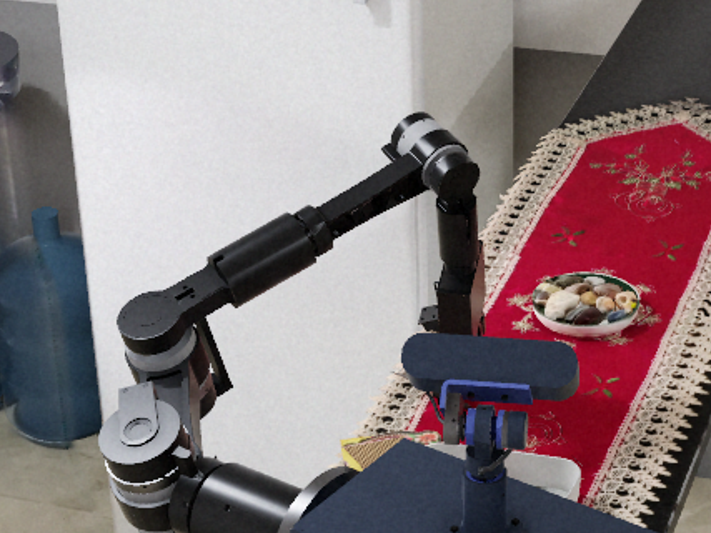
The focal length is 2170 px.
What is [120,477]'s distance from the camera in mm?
2147

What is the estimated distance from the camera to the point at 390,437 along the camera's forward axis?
103.81 inches

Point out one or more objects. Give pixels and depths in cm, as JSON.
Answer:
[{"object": "white bowl", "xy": [586, 332], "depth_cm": 281.6}, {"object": "red lace table runner", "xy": [666, 190], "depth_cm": 319.7}]

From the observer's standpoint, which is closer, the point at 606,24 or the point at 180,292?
the point at 180,292

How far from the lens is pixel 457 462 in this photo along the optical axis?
2051 millimetres

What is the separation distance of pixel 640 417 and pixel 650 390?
0.063m

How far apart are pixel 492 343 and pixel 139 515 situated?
0.469m

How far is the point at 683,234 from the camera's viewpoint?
3.077 m

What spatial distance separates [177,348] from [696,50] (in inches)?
60.89

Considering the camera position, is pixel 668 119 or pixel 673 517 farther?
pixel 668 119

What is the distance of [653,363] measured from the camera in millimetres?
2771

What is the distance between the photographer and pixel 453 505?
6.525ft

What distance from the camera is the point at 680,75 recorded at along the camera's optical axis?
3561mm

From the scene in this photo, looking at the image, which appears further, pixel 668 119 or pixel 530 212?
pixel 668 119

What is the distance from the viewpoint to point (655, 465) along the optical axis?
257.1 cm

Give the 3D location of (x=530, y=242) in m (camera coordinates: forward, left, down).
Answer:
(3.070, -0.247, -0.034)

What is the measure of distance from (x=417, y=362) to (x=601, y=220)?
126.3cm

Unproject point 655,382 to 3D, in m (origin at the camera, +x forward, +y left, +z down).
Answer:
(2.733, -0.378, 0.146)
